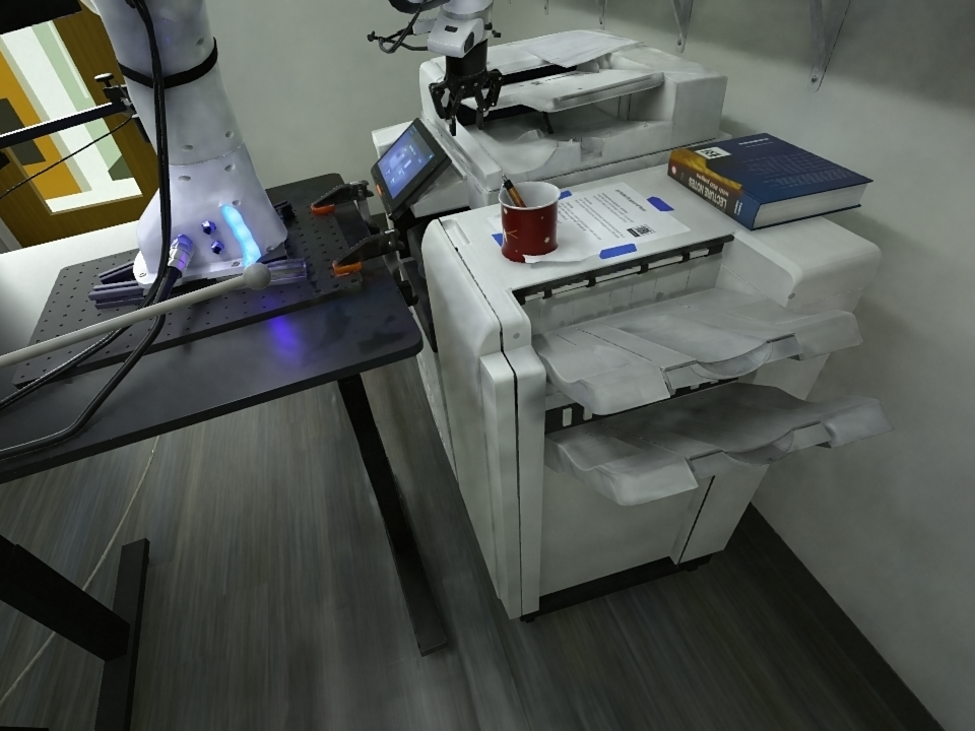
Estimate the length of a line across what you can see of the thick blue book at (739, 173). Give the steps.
Physical size: about 26.3 cm
Opposite edges: (682, 148), (829, 213)
Apparent size = sqrt((829 - 682)^2 + (213 - 148)^2) = 161 px
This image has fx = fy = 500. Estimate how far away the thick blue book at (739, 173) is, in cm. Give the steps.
Depth = focal length * physical size / apparent size = 500 * 26.3 / 161 = 81.7 cm
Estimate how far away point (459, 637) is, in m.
1.33
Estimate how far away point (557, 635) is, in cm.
130.6
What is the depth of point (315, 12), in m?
2.36
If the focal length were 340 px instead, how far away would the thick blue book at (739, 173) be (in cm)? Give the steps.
Depth = focal length * physical size / apparent size = 340 * 26.3 / 161 = 55.5 cm
